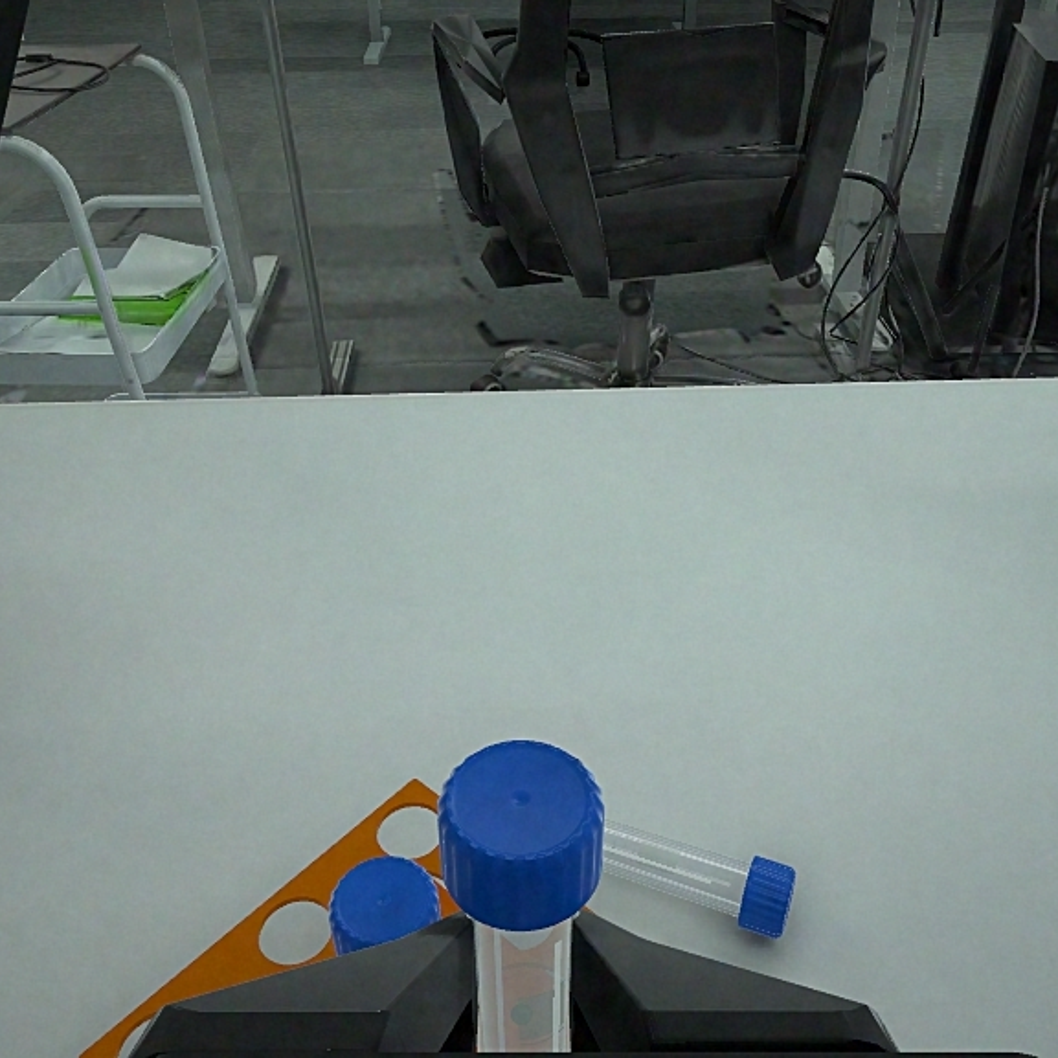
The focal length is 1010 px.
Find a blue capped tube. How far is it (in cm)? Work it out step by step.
Pixel: (673, 875)
Endpoints: (663, 892), (680, 841)
Apparent size = √((680 - 663)² + (892 - 841)²) = 54 px
Real size ≈ 1.6 cm
Depth = focal length × real size / apparent size = 1010 × 1.6 / 54 = 29.9 cm
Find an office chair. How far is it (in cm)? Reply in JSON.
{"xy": [759, 138], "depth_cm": 125.2}
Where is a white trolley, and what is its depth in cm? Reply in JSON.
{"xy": [98, 364], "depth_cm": 136.3}
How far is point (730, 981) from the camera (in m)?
0.091
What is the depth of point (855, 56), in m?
1.222
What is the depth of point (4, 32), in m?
0.181
